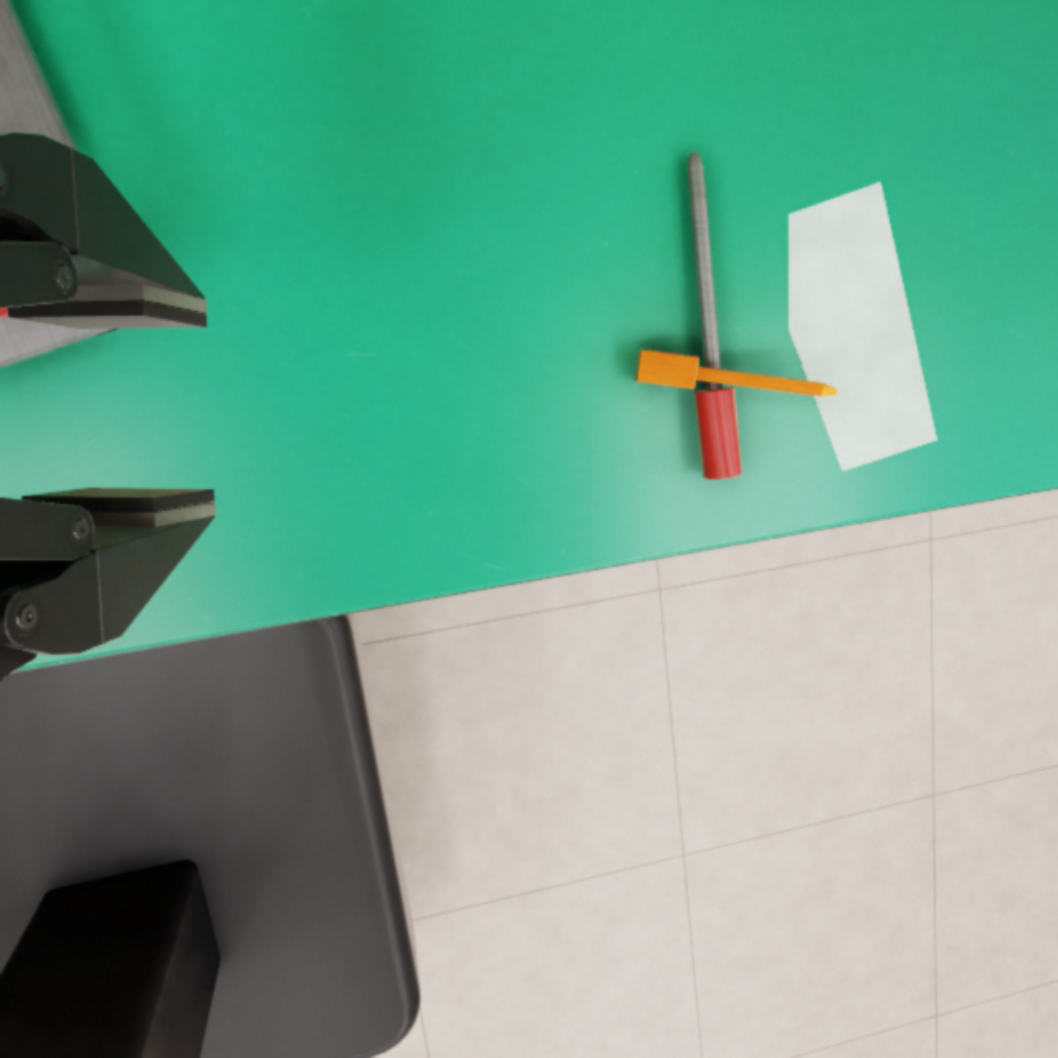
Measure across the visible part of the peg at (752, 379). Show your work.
Actual size ≈ 7.7 cm
Edges: (635, 364), (836, 391)
Apparent size = √((836 - 635)² + (391 - 364)²) = 203 px
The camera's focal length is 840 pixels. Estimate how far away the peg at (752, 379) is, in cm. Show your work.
Distance = focal length × actual size / apparent size = 840 × 7.7 / 203 = 31.9 cm
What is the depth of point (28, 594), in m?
0.109
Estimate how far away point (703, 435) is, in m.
0.323
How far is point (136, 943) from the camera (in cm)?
79.6
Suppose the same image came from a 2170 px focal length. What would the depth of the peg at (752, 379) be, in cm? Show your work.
Distance = focal length × actual size / apparent size = 2170 × 7.7 / 203 = 82.3 cm
